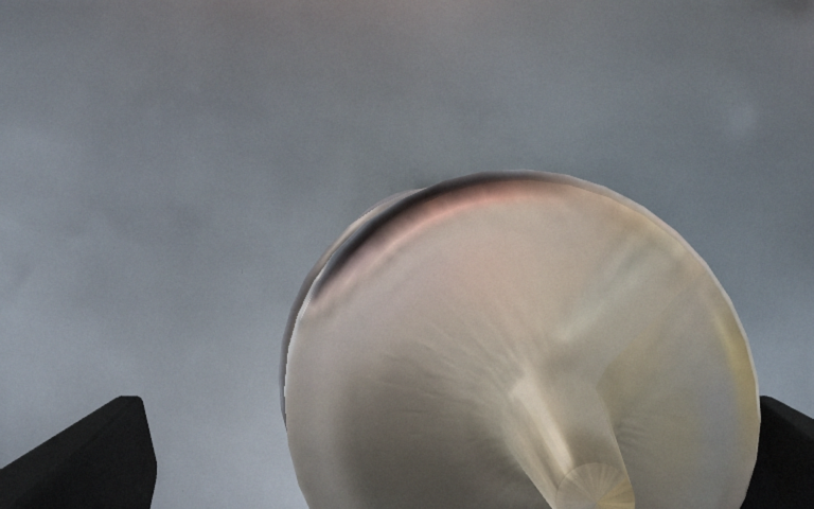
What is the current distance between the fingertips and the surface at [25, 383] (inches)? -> 7.1 in.
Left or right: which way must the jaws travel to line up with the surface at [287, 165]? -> Left.
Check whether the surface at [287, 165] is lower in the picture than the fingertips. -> No.
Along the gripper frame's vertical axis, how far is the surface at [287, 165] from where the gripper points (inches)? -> Down: 0.7 in.
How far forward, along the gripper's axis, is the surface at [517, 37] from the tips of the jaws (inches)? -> 5.9 in.
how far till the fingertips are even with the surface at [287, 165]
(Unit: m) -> 0.135 m.
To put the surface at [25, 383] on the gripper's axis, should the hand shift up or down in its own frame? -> Down.
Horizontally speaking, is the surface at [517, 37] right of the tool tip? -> Yes.
